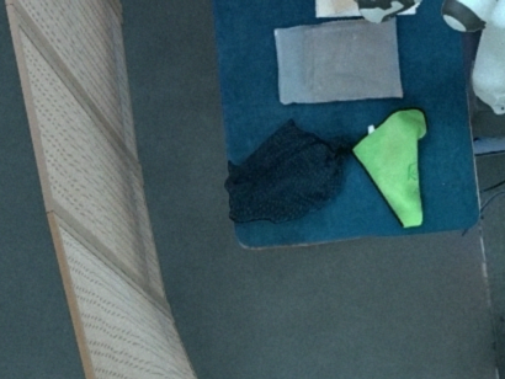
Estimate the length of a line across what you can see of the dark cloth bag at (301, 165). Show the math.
True size ~ 39.9 cm
Edge pixels: (229, 216), (344, 136)
Apparent size = sqrt((344 - 229)**2 + (216 - 136)**2) = 140 px
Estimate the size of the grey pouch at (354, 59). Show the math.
True size ~ 34.7 cm
Edge pixels: (278, 65), (398, 56)
Apparent size = sqrt((398 - 278)**2 + (65 - 56)**2) = 120 px
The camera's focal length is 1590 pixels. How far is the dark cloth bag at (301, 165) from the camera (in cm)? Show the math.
Distance = focal length * true size / apparent size = 1590 * 39.9 / 140 = 453.1 cm
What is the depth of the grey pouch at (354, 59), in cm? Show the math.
Distance = focal length * true size / apparent size = 1590 * 34.7 / 120 = 459.8 cm
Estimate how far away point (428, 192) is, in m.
4.51
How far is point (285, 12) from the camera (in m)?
4.63
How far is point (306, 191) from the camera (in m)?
4.51
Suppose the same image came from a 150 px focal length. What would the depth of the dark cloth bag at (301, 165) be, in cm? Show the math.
Distance = focal length * true size / apparent size = 150 * 39.9 / 140 = 42.8 cm
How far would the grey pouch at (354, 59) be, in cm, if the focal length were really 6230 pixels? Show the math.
Distance = focal length * true size / apparent size = 6230 * 34.7 / 120 = 1801.5 cm
